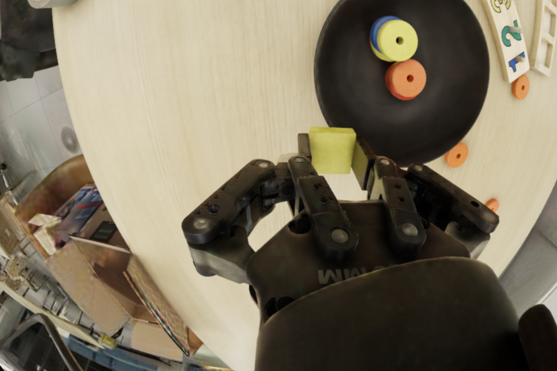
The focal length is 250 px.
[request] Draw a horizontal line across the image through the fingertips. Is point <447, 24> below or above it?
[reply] above
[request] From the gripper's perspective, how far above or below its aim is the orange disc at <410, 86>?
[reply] up by 3.6 cm
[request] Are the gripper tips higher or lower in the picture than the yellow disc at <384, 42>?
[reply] lower
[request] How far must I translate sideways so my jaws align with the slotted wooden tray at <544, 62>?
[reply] right by 36.1 cm
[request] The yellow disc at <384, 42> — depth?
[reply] 17.7 cm
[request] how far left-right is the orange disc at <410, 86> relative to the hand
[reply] right by 8.7 cm
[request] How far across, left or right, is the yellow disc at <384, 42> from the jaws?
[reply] right by 5.1 cm
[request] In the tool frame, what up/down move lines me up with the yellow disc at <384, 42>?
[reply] up by 7.4 cm
